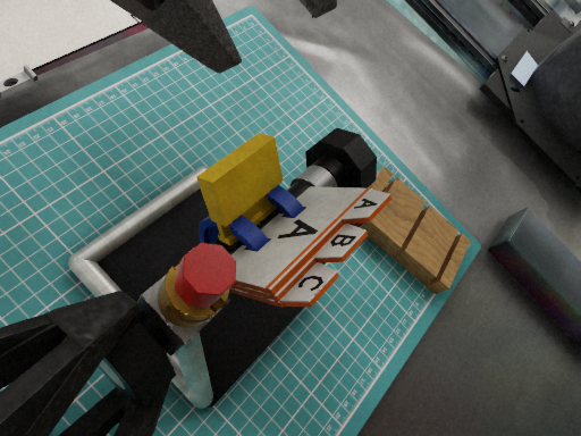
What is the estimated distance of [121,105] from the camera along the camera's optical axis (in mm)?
341

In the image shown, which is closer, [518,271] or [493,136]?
[518,271]

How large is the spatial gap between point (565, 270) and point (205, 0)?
398mm

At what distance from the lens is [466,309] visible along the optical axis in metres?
0.394

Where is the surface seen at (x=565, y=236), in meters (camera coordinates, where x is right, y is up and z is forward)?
(0.277, -0.019, 0.481)

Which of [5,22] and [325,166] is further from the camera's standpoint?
[5,22]

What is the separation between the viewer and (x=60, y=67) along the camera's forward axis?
13.15 inches

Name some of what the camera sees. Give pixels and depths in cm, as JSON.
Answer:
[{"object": "yellow block", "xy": [258, 166], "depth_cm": 21.4}, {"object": "knob", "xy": [339, 143], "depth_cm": 26.2}, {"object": "orange-edged plate", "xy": [263, 268], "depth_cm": 19.4}, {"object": "red cylinder", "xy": [203, 276], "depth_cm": 15.9}]

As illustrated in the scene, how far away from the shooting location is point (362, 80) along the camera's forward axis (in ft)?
1.489

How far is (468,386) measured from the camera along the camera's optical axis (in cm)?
36.5

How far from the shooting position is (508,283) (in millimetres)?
425

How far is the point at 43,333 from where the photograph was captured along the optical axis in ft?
0.544

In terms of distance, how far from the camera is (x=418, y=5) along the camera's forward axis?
0.529 m

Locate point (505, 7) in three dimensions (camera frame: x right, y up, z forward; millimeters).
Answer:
(279, 273, 620)

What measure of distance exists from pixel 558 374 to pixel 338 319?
0.213 m

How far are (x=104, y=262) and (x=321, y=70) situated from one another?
0.860ft

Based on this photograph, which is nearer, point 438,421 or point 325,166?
point 325,166

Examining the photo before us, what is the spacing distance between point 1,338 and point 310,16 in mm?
399
